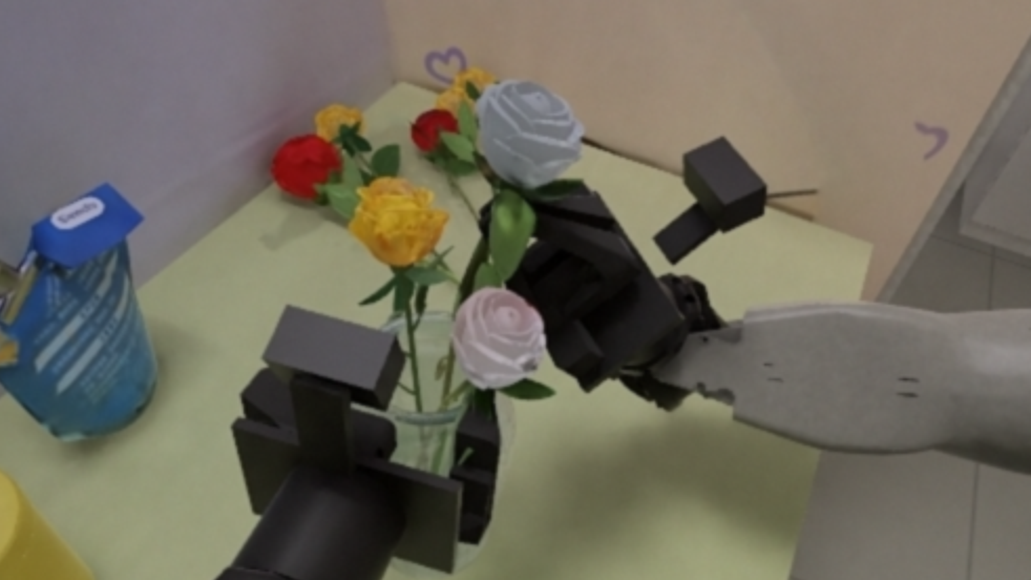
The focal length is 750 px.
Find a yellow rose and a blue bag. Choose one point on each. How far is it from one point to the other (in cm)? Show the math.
Yellow rose: pixel (389, 230), depth ≈ 37.2 cm
Blue bag: pixel (80, 318), depth ≈ 50.9 cm
Difference across the image ≈ 23.9 cm
Depth difference = 50.9 − 37.2 = 13.7 cm
Distance = √(difference across the image² + depth difference²) = √(23.9² + 13.7²) = 27.5 cm
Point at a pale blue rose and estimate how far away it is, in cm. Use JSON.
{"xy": [530, 156], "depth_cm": 30.4}
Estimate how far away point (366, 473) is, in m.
0.314
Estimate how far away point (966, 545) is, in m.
1.429
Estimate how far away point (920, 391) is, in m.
0.433
